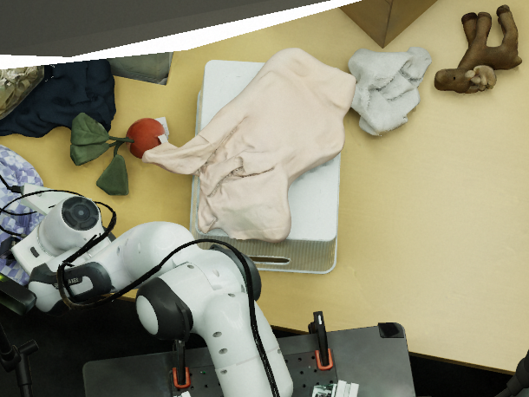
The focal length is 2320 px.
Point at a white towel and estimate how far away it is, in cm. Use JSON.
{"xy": [377, 109], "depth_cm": 461.0}
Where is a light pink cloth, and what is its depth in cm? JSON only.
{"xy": [266, 132], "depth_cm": 434.9}
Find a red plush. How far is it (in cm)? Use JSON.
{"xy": [153, 132], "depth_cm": 452.4}
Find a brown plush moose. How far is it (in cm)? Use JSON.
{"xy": [481, 74], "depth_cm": 463.5}
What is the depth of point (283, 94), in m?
4.386
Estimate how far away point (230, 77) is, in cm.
448.3
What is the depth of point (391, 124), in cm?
460.3
